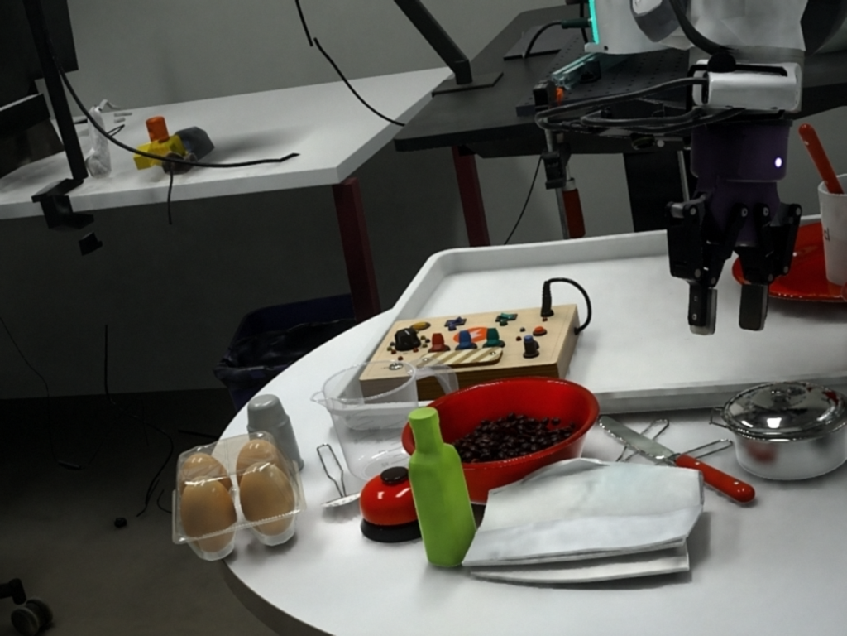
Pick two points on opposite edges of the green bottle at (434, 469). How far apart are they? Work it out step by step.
True size ≈ 12.2 cm
Endpoints: (421, 407), (456, 565)
Size in pixels = √((456 - 421)² + (565 - 407)²) = 162 px
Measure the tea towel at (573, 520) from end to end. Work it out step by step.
True size ≈ 16.4 cm
Endpoints: (482, 520), (697, 520)
Size in pixels = 697 - 482 = 215 px
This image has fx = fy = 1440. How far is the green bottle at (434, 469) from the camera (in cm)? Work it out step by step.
Depth = focal length × true size / size in pixels = 1440 × 12.2 / 162 = 108.4 cm
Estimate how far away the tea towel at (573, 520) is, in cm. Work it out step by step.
Depth = focal length × true size / size in pixels = 1440 × 16.4 / 215 = 109.8 cm
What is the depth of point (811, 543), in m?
1.015
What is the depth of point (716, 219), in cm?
111.3
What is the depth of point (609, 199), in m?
3.117
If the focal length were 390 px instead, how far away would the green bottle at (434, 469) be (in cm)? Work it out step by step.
Depth = focal length × true size / size in pixels = 390 × 12.2 / 162 = 29.4 cm
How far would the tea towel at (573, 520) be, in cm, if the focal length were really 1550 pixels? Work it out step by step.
Depth = focal length × true size / size in pixels = 1550 × 16.4 / 215 = 118.2 cm
